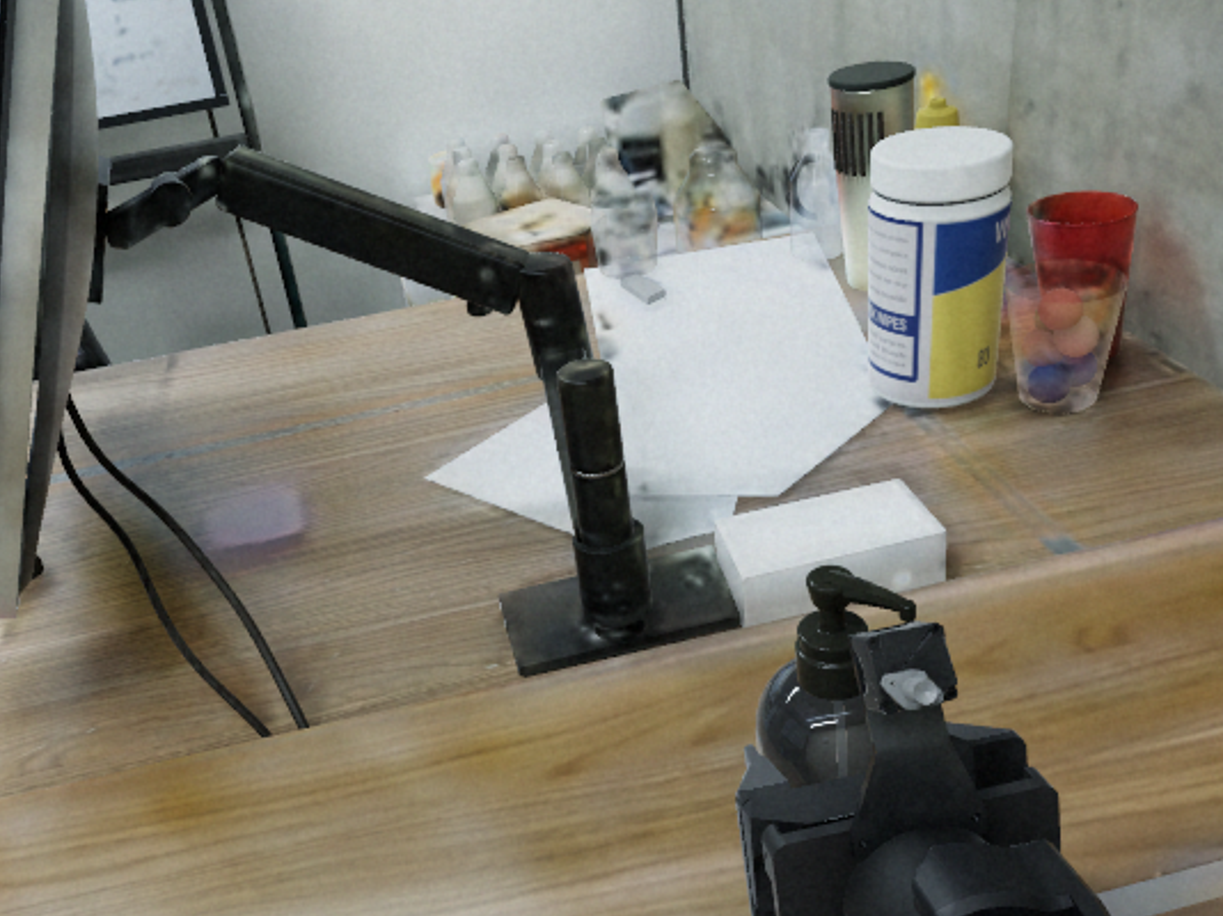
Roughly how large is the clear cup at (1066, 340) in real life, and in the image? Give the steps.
Actual span ≈ 12.7 cm
Opposite edges: (1066, 259), (1066, 411)
Apparent span = 411 - 259 = 152 px
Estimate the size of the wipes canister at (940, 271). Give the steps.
Actual span ≈ 22.7 cm
Opposite edges: (940, 128), (940, 407)
Apparent span = 407 - 128 = 279 px
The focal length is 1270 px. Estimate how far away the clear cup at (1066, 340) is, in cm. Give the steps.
Depth = focal length * actual span / apparent span = 1270 * 12.7 / 152 = 106.1 cm
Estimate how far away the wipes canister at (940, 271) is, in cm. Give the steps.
Depth = focal length * actual span / apparent span = 1270 * 22.7 / 279 = 103.3 cm
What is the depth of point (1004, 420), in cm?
103.9
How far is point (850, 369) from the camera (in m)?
1.151
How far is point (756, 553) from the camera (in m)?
0.848
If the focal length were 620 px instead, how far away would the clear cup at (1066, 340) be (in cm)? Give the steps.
Depth = focal length * actual span / apparent span = 620 * 12.7 / 152 = 51.8 cm
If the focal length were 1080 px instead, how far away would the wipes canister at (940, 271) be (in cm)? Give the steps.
Depth = focal length * actual span / apparent span = 1080 * 22.7 / 279 = 87.9 cm
